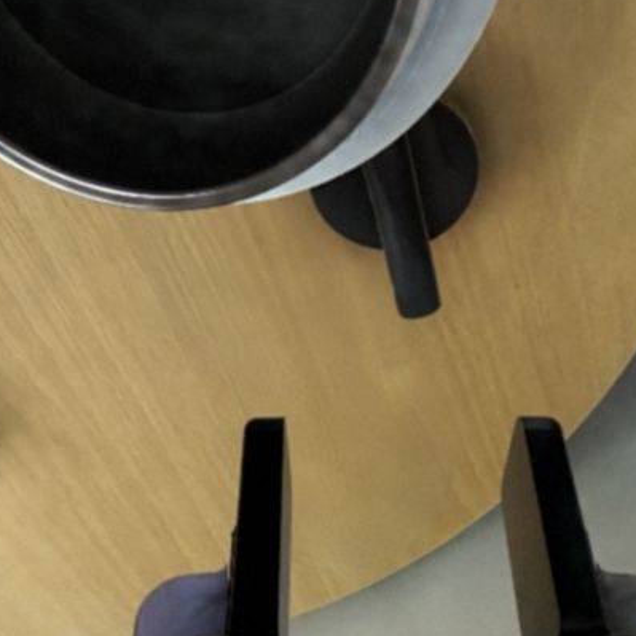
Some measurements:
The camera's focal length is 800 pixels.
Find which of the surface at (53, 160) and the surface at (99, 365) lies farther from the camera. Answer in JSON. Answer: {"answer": "surface at (99, 365)"}
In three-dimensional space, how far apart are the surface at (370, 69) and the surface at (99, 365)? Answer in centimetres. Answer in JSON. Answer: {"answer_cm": 34.2}
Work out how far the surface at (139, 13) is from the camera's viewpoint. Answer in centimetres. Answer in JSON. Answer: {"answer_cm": 18.1}
